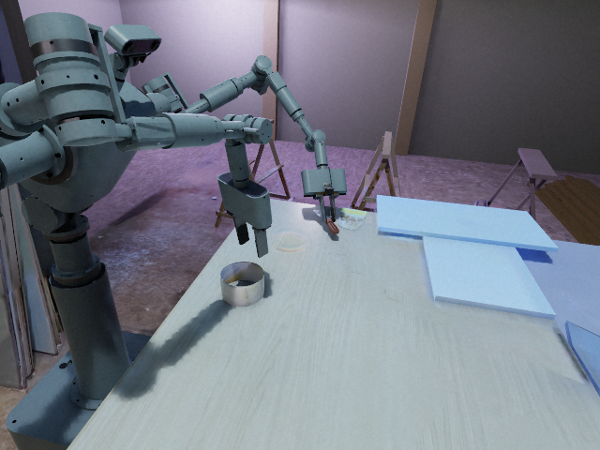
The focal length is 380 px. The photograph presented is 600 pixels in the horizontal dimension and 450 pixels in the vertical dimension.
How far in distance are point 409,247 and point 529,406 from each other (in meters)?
0.595

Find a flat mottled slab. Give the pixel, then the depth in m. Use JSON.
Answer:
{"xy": [352, 219], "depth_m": 1.419}

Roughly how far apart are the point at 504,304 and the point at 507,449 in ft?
1.375

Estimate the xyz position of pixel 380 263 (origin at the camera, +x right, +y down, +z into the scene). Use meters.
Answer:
(0.248, 0.120, 1.169)

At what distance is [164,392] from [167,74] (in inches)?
40.00

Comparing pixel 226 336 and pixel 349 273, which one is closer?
pixel 226 336

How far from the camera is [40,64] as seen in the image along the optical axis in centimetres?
42.5

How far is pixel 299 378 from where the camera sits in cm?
77.7

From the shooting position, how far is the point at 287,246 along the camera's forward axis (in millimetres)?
1234

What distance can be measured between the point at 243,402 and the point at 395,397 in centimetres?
29.7

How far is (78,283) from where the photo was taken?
3.824ft

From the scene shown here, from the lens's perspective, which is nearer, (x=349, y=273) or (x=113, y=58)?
(x=113, y=58)

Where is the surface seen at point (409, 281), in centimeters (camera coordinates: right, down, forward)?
(31.6, 16.4, 109.5)

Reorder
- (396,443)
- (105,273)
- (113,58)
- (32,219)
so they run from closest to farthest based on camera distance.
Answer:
(396,443) → (113,58) → (32,219) → (105,273)

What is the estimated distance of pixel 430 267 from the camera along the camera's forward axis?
1.134m

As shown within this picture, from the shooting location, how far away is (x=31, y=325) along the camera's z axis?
6.232 ft

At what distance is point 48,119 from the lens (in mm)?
775

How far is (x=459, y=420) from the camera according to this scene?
71.1 centimetres
